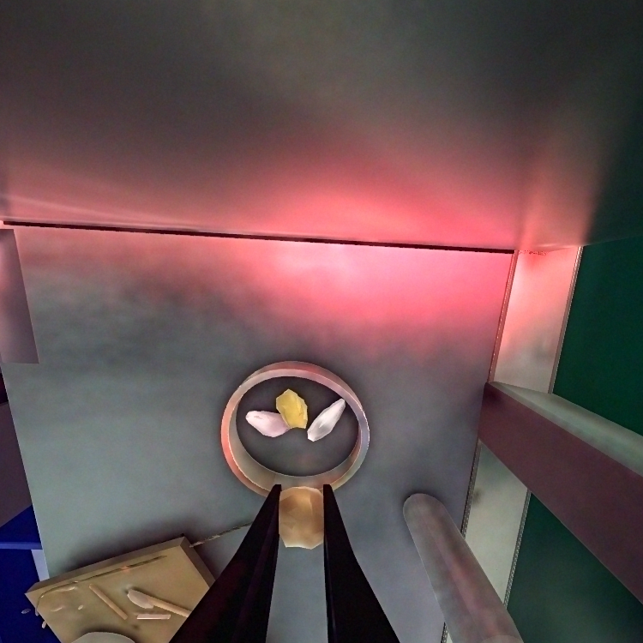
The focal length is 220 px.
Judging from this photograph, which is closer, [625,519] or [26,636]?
[625,519]

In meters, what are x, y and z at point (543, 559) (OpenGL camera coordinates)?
(0.158, -0.171, -0.157)

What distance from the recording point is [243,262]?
12.2 centimetres

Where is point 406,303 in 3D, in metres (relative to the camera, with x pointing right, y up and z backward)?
(0.048, 0.010, -0.125)

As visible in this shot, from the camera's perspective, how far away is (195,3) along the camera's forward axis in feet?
0.072

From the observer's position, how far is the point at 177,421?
13.7cm

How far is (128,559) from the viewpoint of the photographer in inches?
5.55

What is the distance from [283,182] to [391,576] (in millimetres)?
249

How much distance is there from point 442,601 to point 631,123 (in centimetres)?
17.5

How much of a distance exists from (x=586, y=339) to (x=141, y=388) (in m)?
0.273

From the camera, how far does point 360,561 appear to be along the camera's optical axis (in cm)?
15.3

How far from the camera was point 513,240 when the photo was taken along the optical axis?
0.101m

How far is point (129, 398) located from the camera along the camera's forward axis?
0.443 ft

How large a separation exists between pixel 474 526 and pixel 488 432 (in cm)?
7.5

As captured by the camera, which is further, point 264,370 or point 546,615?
point 546,615

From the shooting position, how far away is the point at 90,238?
12.0cm

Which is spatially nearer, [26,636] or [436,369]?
[436,369]

